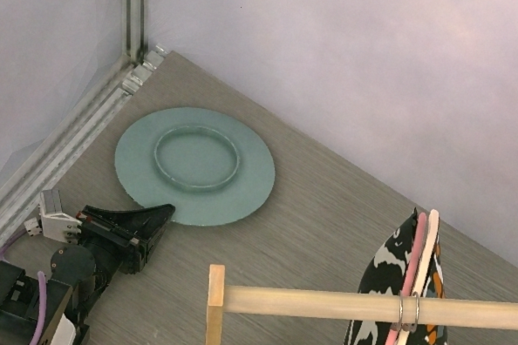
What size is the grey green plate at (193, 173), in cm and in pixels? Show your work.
Actual span ≈ 22.0 cm
Opposite edges: (115, 153), (274, 180)
Apparent span = √((274 − 115)² + (180 − 153)²) = 161 px
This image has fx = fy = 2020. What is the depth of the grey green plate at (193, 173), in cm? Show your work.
Distance from the camera = focal length × actual span ÷ apparent span = 2020 × 22.0 ÷ 161 = 276.0 cm
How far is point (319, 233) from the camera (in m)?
2.757
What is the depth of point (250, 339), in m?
2.672
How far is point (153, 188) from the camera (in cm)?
270.9
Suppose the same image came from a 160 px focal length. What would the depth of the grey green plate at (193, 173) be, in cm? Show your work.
Distance from the camera = focal length × actual span ÷ apparent span = 160 × 22.0 ÷ 161 = 21.9 cm
